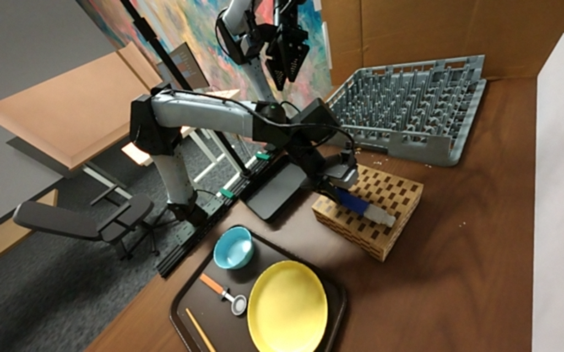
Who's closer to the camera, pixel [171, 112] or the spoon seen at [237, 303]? Pixel [171, 112].
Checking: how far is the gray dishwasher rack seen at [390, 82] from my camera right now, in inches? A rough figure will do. The camera is 34 in from the gray dishwasher rack seen at [390, 82].
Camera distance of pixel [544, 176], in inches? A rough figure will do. Somewhere near 15 in.
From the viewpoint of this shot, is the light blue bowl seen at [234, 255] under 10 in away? No
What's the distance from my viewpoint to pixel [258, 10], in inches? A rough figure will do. About 44 in.
